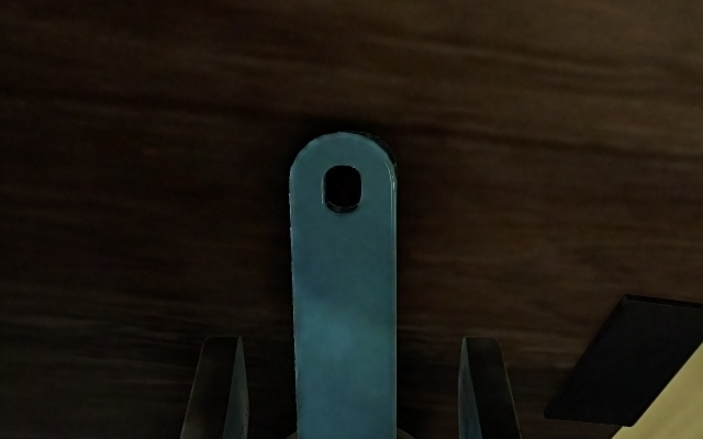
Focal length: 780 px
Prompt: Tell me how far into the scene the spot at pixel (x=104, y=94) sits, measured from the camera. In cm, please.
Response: 14.4 cm.

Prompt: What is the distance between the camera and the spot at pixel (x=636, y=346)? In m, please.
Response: 0.196 m.

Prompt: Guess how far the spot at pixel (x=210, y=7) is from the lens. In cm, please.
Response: 13.3 cm.

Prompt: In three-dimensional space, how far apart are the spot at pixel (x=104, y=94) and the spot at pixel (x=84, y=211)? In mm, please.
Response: 30 mm.

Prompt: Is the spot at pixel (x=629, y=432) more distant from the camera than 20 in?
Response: Yes.

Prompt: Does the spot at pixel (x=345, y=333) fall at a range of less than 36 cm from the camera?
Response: Yes.

